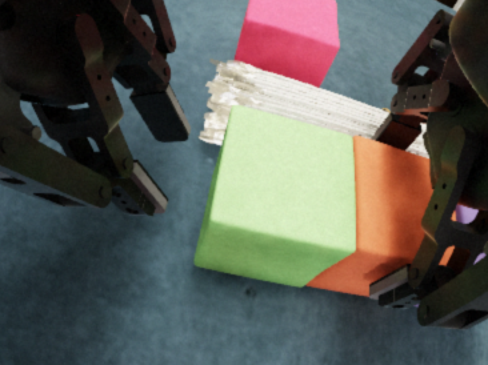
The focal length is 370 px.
Find the depth of the green cube near [302, 183]. No need to be exact.
17 cm
Does the green cube near [302, 183] surpass 10 cm in width? (yes/no)
no
